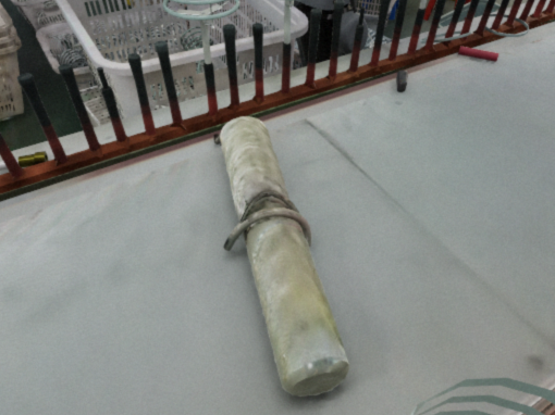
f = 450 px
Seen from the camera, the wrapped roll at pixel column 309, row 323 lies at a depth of 450 millimetres.
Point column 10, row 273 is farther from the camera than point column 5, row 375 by 97 millimetres.
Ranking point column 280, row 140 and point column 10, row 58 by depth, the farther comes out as point column 10, row 58.
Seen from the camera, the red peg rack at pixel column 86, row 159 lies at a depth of 717 millimetres.
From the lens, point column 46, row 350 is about 501 millimetres away.
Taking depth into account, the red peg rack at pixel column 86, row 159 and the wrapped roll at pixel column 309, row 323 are 467 millimetres apart.
